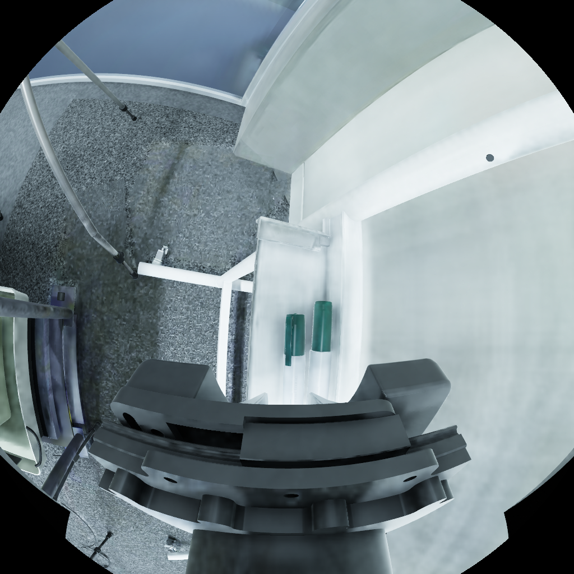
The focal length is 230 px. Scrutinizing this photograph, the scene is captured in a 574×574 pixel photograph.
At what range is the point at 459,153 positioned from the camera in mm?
99

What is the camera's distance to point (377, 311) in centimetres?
51.5

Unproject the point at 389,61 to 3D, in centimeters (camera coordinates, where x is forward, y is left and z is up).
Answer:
(38.4, -29.0, 63.8)

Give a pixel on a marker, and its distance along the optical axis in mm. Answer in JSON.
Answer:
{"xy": [292, 380], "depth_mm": 168}

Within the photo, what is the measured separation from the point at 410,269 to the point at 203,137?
3.211ft

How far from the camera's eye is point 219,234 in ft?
2.751

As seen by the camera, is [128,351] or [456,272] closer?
[456,272]

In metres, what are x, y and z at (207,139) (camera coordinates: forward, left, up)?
(0.844, 0.357, 0.659)

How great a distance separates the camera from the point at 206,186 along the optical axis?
0.829 meters

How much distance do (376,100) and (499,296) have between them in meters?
0.695

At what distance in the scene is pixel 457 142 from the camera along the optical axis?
0.320ft

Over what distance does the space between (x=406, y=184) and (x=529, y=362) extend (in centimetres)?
34.7

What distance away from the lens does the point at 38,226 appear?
1.570 feet

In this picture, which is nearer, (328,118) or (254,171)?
(328,118)

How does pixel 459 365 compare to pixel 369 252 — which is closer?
pixel 459 365

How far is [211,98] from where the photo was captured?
2.846ft

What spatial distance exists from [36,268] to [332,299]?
97.7 centimetres

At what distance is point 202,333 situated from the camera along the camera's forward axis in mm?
769
